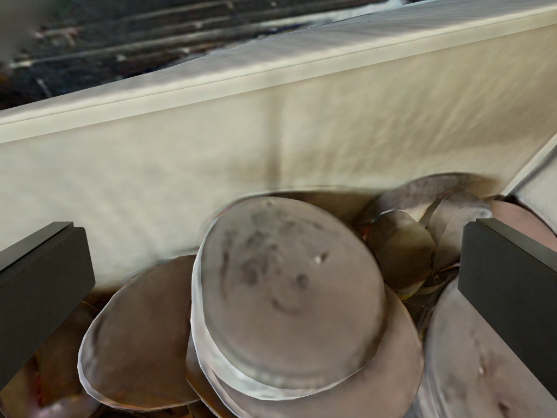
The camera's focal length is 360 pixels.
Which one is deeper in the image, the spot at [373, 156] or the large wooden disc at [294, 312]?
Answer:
spot at [373, 156]
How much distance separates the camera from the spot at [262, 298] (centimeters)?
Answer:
10.4
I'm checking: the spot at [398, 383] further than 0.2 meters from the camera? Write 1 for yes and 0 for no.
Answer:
0
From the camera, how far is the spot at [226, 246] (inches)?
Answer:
4.4
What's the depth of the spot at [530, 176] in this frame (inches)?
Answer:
8.1
